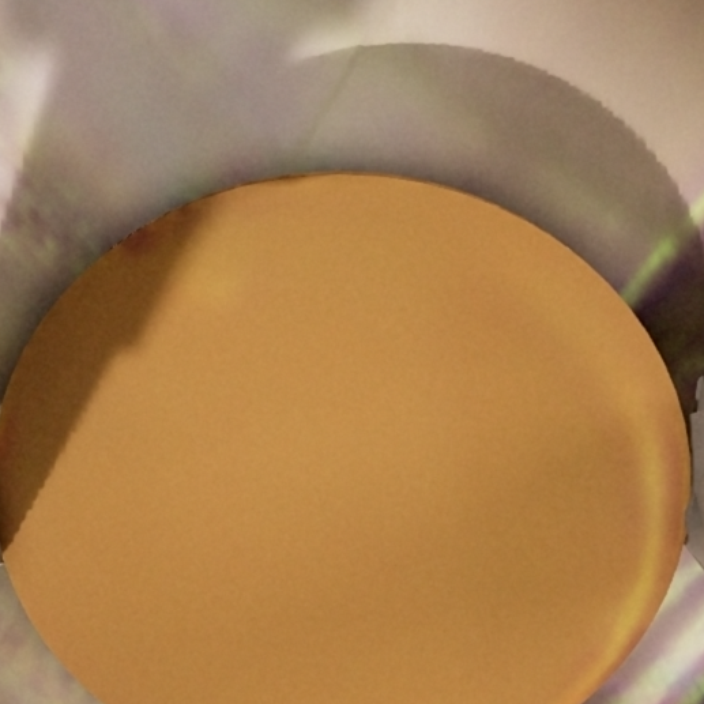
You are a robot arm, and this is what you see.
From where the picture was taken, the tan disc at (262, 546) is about 7.0 centimeters away.
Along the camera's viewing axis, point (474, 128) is 7.1 centimeters out.
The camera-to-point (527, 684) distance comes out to 7.5 centimeters.
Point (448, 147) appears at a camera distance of 7.1 centimeters.
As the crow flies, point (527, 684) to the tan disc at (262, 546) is 2.7 centimeters.
